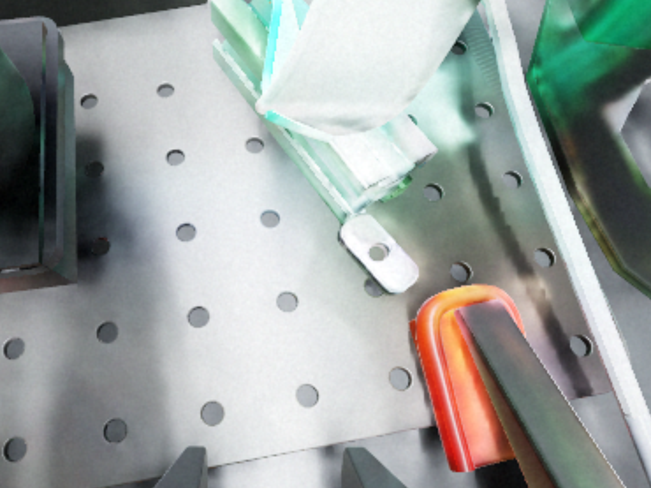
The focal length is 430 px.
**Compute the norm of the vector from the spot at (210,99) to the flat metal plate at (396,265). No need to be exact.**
About 3 inches apart.

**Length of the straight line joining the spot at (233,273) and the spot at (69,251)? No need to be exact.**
I get 2 inches.

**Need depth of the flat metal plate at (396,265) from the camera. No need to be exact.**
Roughly 5 inches from the viewpoint.

